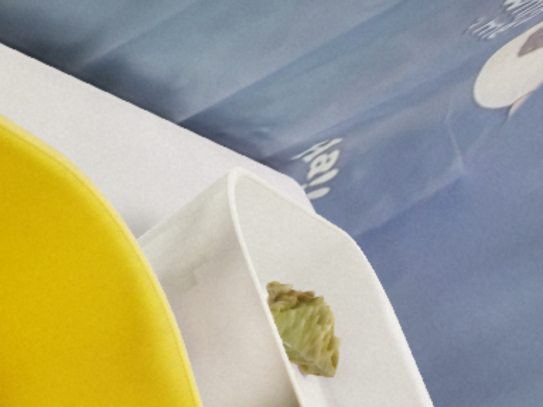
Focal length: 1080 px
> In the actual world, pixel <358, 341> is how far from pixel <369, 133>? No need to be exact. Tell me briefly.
The Euclidean distance from pixel <358, 341> to pixel <369, 133> measures 26 centimeters.
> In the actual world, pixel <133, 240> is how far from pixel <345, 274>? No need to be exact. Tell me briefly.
The distance separating pixel <133, 240> and pixel <345, 274> is roughly 33 centimeters.
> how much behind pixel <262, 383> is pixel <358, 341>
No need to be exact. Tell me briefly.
The extra depth of pixel <358, 341> over pixel <262, 383> is 24 centimeters.
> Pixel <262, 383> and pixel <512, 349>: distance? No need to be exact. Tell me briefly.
The distance separating pixel <262, 383> and pixel <512, 349> is roughly 58 centimeters.
